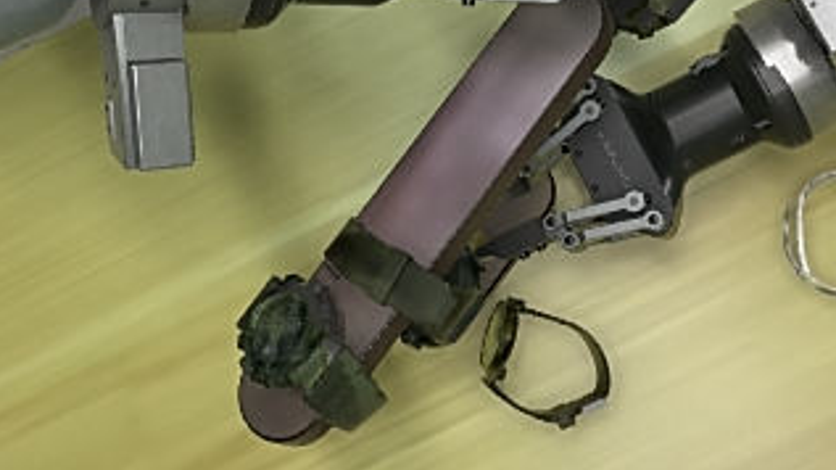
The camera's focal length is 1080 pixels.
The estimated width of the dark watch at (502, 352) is 7.6 cm.
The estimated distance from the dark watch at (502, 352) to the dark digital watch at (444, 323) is 10.8 cm.
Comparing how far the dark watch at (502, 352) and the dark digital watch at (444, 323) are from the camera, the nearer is the dark digital watch.
